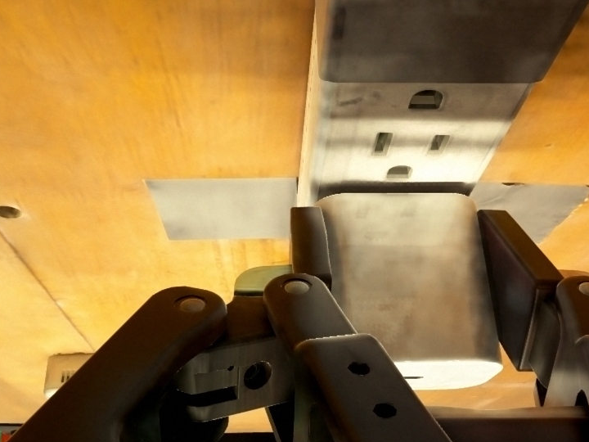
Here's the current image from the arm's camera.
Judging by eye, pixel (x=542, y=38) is 11.5 cm from the camera.
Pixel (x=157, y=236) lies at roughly 24.9 cm from the camera.
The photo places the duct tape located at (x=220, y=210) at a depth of 23.1 cm.
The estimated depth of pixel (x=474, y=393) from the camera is 54.2 cm.
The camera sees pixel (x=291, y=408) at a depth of 12.1 cm.
